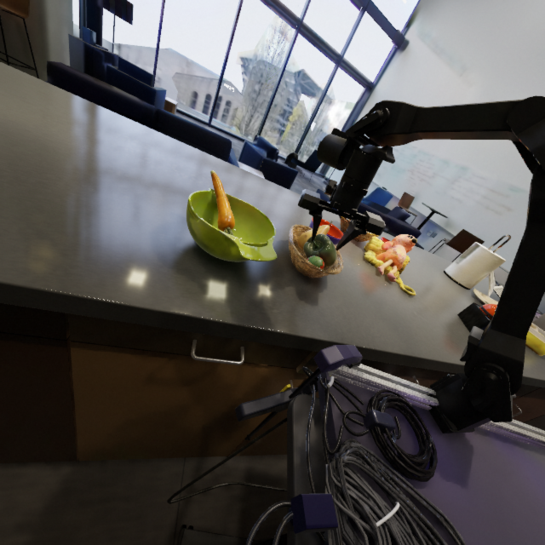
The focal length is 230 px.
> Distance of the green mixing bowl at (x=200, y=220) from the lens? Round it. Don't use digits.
forty centimetres
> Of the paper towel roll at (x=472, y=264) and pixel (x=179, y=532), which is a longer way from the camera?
the paper towel roll at (x=472, y=264)
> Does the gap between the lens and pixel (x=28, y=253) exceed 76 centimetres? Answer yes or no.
no
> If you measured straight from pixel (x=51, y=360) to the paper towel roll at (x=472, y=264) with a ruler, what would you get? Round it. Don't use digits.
one hundred sixty-five centimetres
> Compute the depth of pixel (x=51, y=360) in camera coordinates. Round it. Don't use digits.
forty-two centimetres
